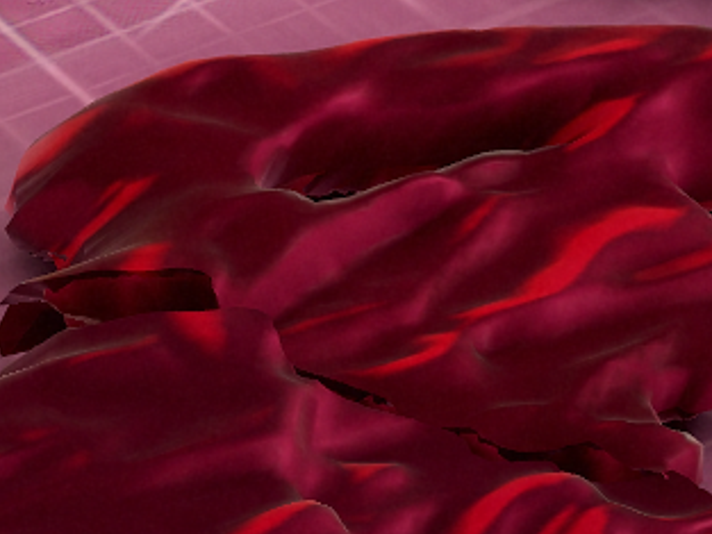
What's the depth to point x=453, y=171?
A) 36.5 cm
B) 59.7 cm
B)

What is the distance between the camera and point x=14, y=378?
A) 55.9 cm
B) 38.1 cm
A)

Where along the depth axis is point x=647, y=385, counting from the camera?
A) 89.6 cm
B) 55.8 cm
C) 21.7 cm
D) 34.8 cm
B)

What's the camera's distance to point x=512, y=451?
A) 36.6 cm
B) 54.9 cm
B)

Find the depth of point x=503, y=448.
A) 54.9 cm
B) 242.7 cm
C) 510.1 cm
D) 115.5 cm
A)

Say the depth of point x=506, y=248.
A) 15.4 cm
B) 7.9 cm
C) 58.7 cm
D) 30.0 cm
C)

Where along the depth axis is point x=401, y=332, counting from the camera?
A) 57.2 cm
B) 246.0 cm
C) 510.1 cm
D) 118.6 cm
A)

